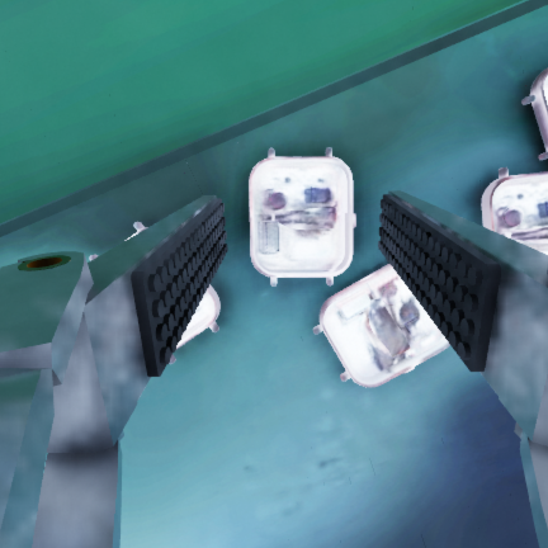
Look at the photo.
what depth is the pink casing seen at [292, 202] at
Tell me briefly.
Answer: The depth is 14.5 centimetres.
what depth is the point at [107, 449] at
Tell me briefly.
Answer: The depth is 5.6 centimetres.
what depth is the point at [478, 61] at
Tell me briefly.
Answer: The depth is 14.0 centimetres.
what depth is the point at [247, 523] at
Tell me briefly.
Answer: The depth is 16.6 centimetres.
what depth is the point at [538, 189] at
Tell me briefly.
Answer: The depth is 14.0 centimetres.
what depth is the point at [173, 393] at
Tell me briefly.
Answer: The depth is 16.1 centimetres.
Say the depth of the point at [174, 142]. Tell me briefly.
Answer: 14.9 centimetres or so.
distance camera the point at [152, 171]
Tell me briefly.
Answer: 15.1 centimetres from the camera.
